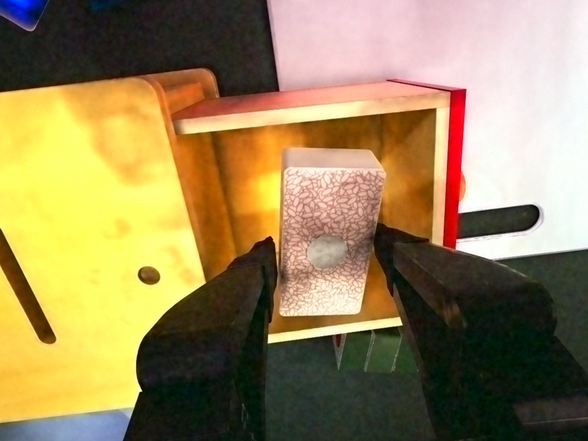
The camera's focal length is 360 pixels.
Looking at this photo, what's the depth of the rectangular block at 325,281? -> 149 mm
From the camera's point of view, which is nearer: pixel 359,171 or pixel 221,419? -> Pixel 221,419
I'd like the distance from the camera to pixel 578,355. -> 321 mm
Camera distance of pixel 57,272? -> 150 mm
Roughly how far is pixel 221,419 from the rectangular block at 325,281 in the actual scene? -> 86 mm
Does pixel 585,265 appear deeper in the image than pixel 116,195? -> Yes
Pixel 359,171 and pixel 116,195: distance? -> 90 mm
